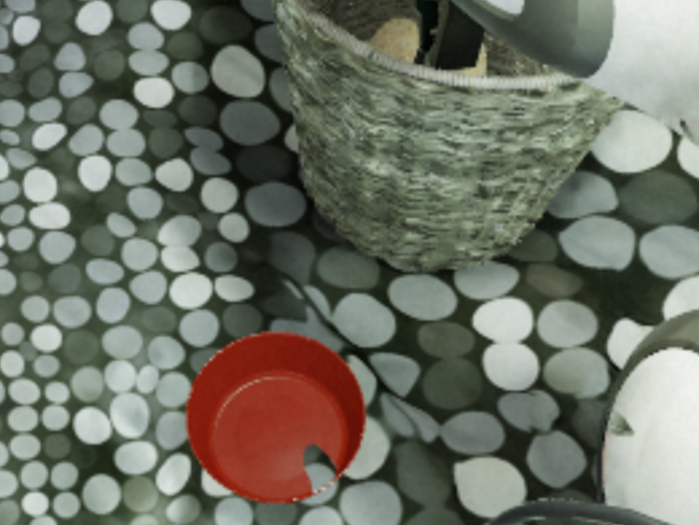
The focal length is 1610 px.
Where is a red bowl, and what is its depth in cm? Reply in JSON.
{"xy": [248, 410], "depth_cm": 111.1}
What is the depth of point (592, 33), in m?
0.594
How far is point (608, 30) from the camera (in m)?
0.591
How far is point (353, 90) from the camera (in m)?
0.983
